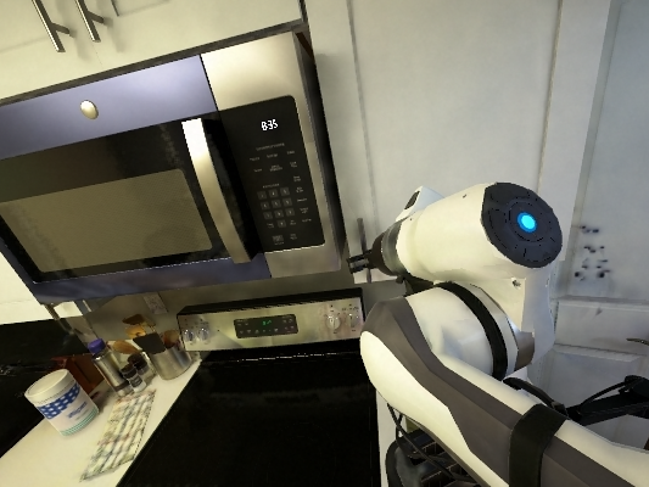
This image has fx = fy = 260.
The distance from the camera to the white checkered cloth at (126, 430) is 931 mm.
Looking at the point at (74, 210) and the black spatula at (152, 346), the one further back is the black spatula at (152, 346).
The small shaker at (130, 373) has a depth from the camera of 1048 mm.
